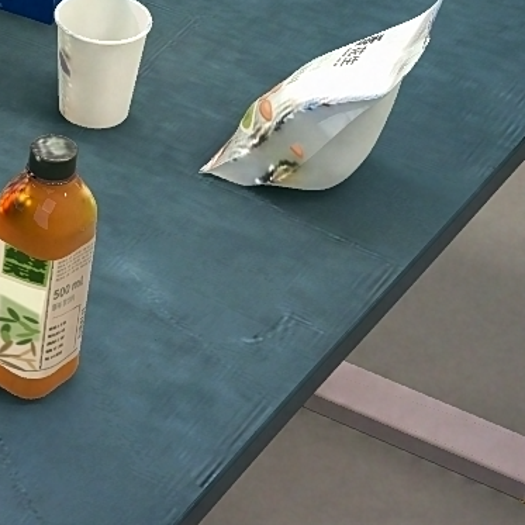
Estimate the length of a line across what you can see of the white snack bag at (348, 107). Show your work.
Actual span ≈ 7.7 cm
Edges: (313, 59), (375, 143)
Apparent span = √((375 − 313)² + (143 − 59)²) = 104 px
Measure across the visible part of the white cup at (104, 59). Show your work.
Actual span ≈ 6.3 cm
Edges: (57, 59), (140, 59)
Apparent span = 140 − 57 = 83 px
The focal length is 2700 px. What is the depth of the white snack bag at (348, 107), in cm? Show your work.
Distance = focal length × actual span ÷ apparent span = 2700 × 7.7 ÷ 104 = 199.9 cm
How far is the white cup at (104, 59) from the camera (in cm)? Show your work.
Distance = focal length × actual span ÷ apparent span = 2700 × 6.3 ÷ 83 = 204.9 cm
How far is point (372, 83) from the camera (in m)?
1.92
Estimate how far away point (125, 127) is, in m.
2.07
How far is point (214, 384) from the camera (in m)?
1.82
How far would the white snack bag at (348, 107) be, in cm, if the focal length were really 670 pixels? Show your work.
Distance = focal length × actual span ÷ apparent span = 670 × 7.7 ÷ 104 = 49.6 cm
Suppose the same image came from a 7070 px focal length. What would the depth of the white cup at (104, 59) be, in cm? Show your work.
Distance = focal length × actual span ÷ apparent span = 7070 × 6.3 ÷ 83 = 536.6 cm
